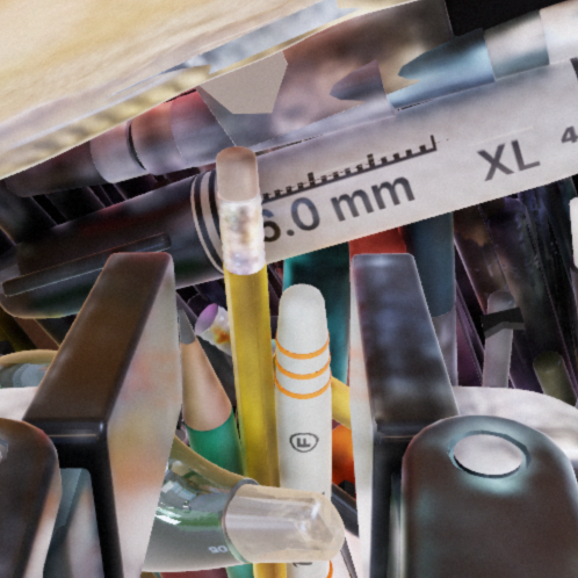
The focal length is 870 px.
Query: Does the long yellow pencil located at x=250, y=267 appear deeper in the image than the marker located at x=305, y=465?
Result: no
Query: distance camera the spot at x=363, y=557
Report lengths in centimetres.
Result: 8.1 centimetres
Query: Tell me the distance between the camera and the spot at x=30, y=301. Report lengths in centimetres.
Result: 17.6 centimetres
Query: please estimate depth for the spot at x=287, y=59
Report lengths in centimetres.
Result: 15.0 centimetres
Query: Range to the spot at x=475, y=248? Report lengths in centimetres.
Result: 20.1 centimetres
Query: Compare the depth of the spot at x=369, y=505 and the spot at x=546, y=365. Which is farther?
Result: the spot at x=546, y=365
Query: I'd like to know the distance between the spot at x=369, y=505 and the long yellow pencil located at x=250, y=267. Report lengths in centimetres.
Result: 7.6 centimetres
